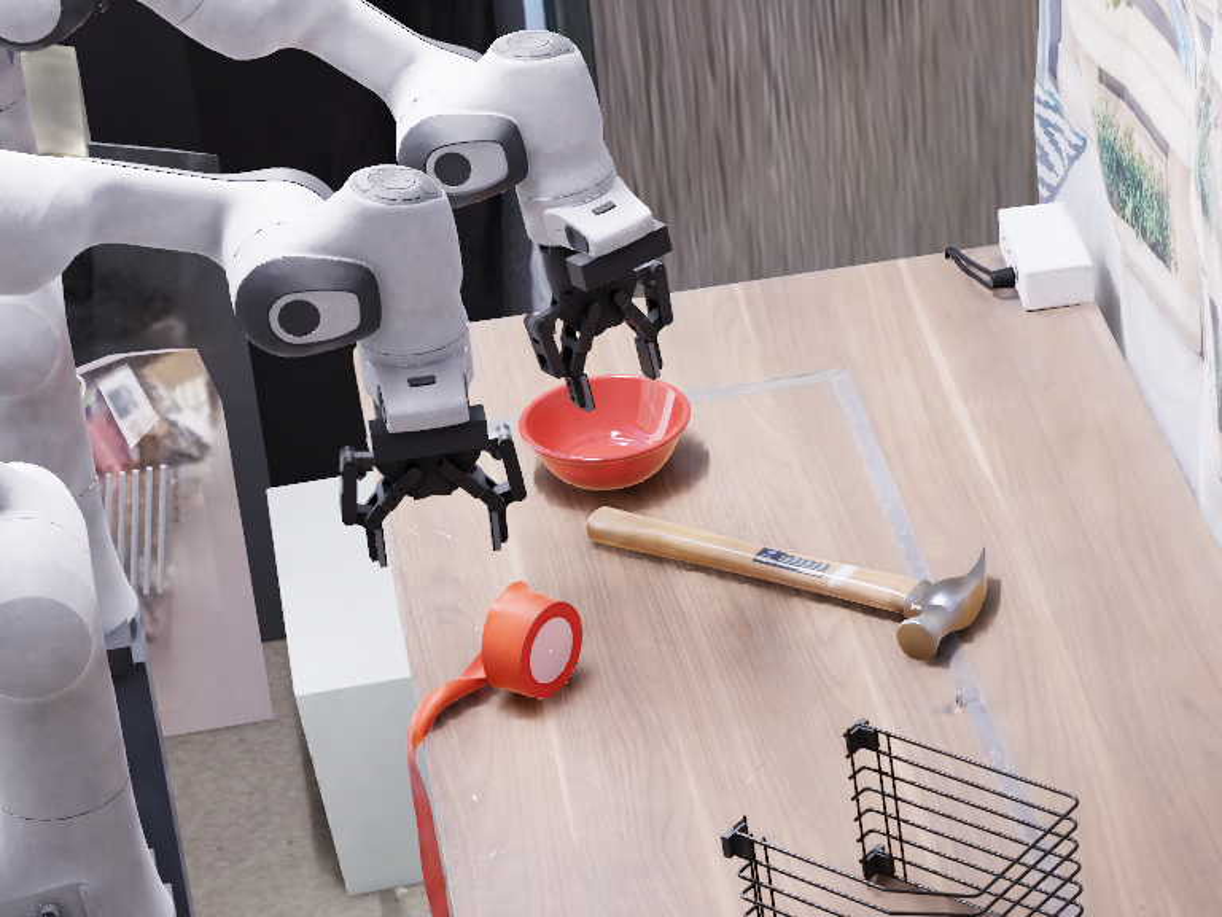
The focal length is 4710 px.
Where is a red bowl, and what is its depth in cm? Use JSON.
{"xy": [645, 440], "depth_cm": 451.4}
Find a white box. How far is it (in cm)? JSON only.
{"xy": [1042, 247], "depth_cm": 468.3}
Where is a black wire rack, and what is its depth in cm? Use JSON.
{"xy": [743, 849], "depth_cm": 367.6}
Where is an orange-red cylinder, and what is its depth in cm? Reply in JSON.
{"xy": [509, 655], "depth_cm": 410.4}
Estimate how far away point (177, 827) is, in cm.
446.1
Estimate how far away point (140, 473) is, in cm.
559.1
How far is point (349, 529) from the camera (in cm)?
562.9
